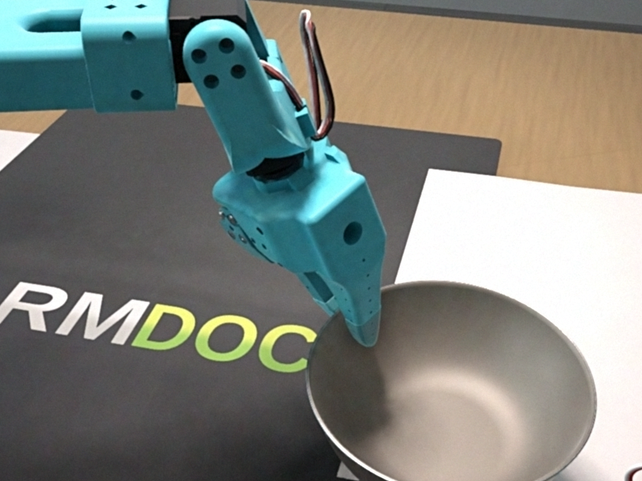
The camera depth at the surface at (556, 187) is 61.4cm.
The camera depth at the surface at (219, 35) is 26.6cm.
The camera depth at the surface at (620, 372) is 46.2cm.
The camera depth at the surface at (273, 211) is 31.6cm.
The camera depth at the surface at (405, 81) is 76.6cm.
The camera depth at the surface at (341, 451) is 31.7cm.
Between the surface at (273, 211) and the surface at (405, 81), the distance is 48.2cm.
The distance from the camera to the surface at (400, 391) comes out to 38.9cm.
